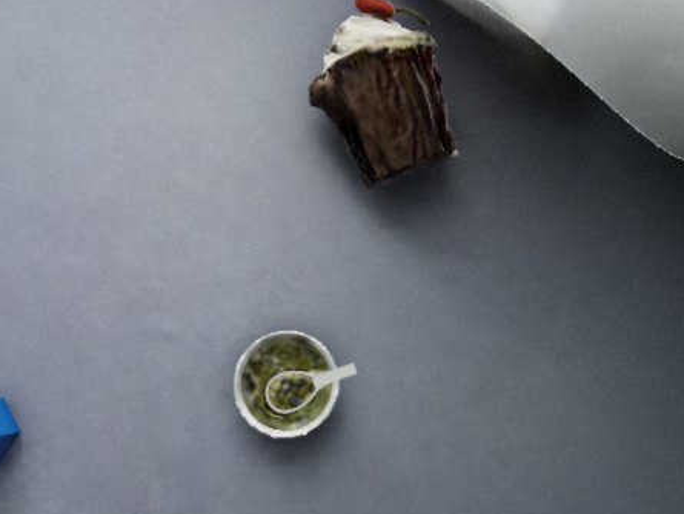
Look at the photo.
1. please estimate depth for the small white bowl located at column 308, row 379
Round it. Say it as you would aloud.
twenty-four centimetres
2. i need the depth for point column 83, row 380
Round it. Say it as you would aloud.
twenty-six centimetres
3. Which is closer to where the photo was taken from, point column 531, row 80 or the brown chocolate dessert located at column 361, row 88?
the brown chocolate dessert located at column 361, row 88
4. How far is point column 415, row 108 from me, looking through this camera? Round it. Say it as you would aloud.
twenty-four centimetres
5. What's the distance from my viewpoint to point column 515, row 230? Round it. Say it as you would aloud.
twenty-eight centimetres
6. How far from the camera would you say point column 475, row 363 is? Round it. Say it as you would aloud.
twenty-seven centimetres
